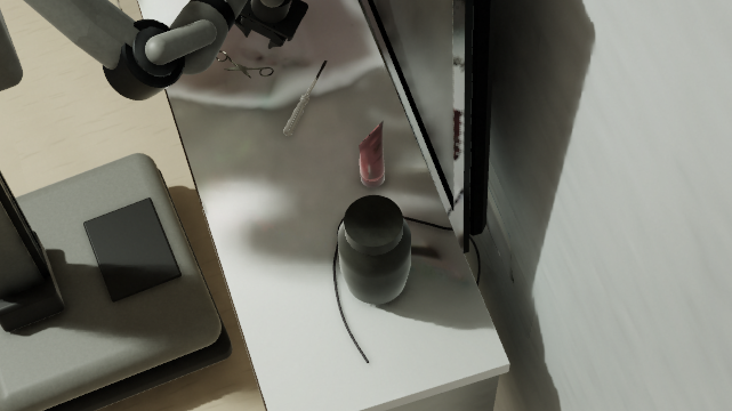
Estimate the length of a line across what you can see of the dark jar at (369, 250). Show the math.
Actual size ≈ 10.2 cm
Endpoints: (338, 250), (411, 250)
Size in the image = 411 − 338 = 73 px
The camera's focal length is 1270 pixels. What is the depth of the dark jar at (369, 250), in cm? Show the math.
Depth = focal length × actual size / size in the image = 1270 × 10.2 / 73 = 177.5 cm
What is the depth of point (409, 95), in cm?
186.3
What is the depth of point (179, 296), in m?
2.53
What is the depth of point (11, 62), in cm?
186.8
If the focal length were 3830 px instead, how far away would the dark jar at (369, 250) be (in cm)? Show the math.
Depth = focal length × actual size / size in the image = 3830 × 10.2 / 73 = 535.2 cm
